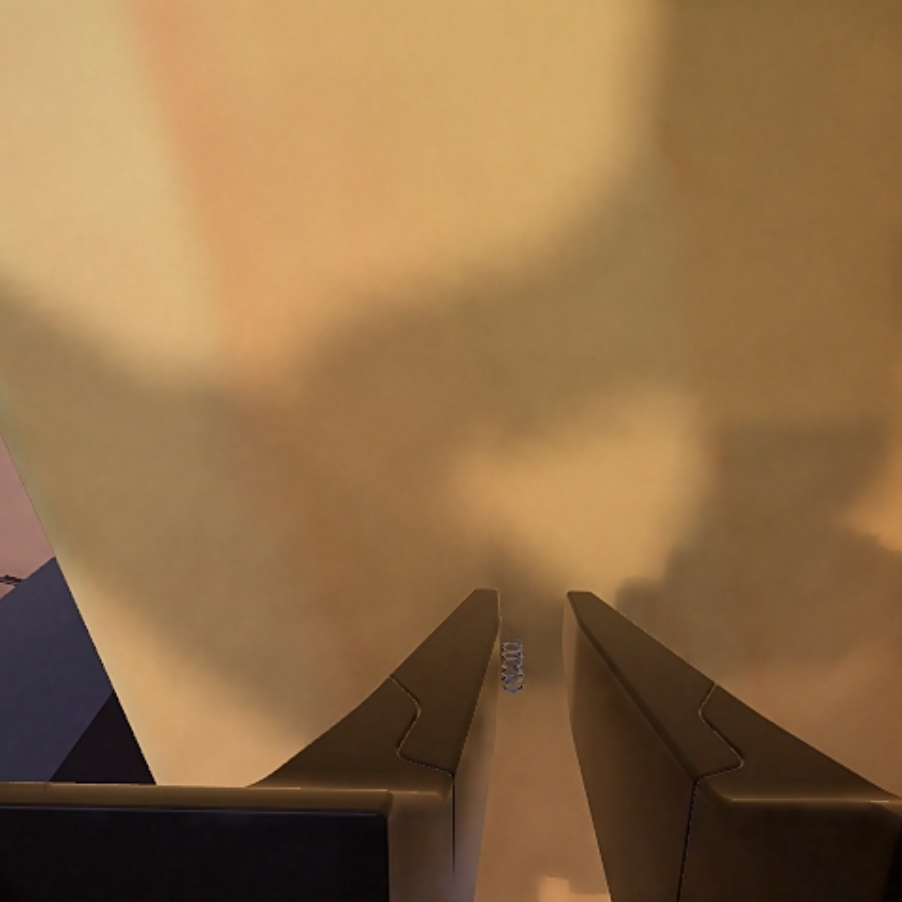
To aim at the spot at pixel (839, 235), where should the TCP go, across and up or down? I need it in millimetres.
right 65 mm, up 62 mm
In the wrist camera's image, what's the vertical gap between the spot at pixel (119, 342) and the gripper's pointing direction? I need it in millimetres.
up 43 mm
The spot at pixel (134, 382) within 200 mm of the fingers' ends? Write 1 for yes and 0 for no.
1
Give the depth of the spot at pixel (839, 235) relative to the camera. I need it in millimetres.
132 mm
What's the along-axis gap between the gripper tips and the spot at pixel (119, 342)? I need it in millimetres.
26 mm
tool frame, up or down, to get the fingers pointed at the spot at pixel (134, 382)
up
